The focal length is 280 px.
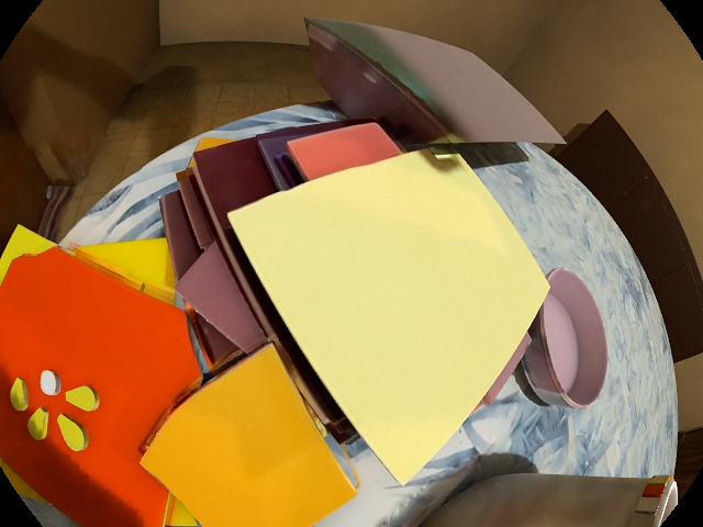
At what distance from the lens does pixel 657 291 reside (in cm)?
84.6

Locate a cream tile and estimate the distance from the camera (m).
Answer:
(431, 254), 0.118 m

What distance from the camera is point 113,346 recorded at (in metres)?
0.09

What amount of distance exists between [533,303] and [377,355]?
4.03 inches

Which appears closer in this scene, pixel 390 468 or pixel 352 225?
pixel 390 468

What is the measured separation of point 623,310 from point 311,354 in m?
0.46

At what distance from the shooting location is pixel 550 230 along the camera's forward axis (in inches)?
10.19

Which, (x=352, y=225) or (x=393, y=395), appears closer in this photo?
(x=393, y=395)

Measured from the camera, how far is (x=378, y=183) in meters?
0.12

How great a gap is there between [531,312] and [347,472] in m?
0.13

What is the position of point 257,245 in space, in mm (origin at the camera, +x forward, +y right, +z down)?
(93, -32, -6)

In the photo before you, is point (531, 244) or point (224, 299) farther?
point (531, 244)

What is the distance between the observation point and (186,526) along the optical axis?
72 mm

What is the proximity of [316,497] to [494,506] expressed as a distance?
8.6 cm

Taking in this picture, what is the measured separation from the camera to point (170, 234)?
0.12 m

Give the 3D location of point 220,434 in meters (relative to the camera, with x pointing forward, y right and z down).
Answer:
(0.084, -0.050, 0.065)

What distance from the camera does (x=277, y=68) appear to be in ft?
4.58

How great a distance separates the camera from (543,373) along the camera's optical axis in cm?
13.9
